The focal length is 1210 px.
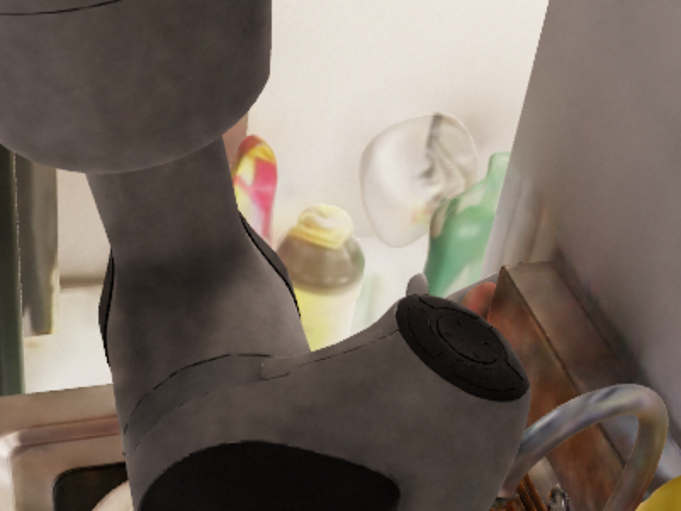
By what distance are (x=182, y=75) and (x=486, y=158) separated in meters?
2.125

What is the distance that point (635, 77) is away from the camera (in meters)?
0.903

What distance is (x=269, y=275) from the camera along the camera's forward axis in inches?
23.10

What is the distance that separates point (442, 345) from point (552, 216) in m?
0.553

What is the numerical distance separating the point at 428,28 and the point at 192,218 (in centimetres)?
172.9

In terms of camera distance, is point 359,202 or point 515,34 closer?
point 515,34

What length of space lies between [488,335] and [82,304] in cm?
176.5

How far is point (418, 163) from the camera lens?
7.158 feet

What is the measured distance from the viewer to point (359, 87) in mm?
2255

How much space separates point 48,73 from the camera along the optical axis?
35.0cm

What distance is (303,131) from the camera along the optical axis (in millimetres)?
2284

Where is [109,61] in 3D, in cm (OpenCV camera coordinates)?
(-6.7, -5.6, 34.9)

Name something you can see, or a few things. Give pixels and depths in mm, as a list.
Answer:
- tap spout (651, 447): 755 mm

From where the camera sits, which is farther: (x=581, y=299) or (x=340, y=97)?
(x=340, y=97)

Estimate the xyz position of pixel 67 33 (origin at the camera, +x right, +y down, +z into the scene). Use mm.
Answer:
(-77, -63, 341)

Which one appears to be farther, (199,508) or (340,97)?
(340,97)

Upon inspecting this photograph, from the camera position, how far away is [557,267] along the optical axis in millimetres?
1042

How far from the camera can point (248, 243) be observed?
0.583m
